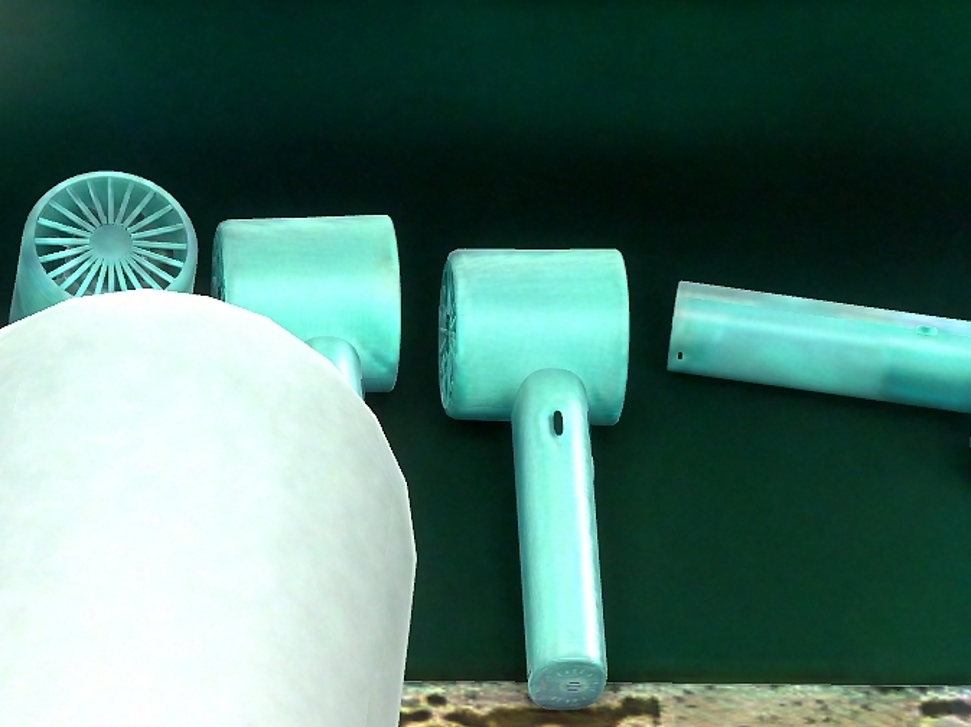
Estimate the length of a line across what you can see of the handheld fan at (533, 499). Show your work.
Real span ≈ 14.4 cm
Edges: (533, 249), (533, 703)
Span in the image = 703 - 249 = 454 px
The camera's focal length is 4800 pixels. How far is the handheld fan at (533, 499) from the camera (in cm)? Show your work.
Depth = focal length * real span / span in the image = 4800 * 14.4 / 454 = 152.2 cm
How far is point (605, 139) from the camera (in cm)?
157.0
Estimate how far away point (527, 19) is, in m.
1.595
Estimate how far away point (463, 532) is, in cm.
146.6
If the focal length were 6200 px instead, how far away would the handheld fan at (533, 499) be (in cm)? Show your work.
Depth = focal length * real span / span in the image = 6200 * 14.4 / 454 = 196.7 cm
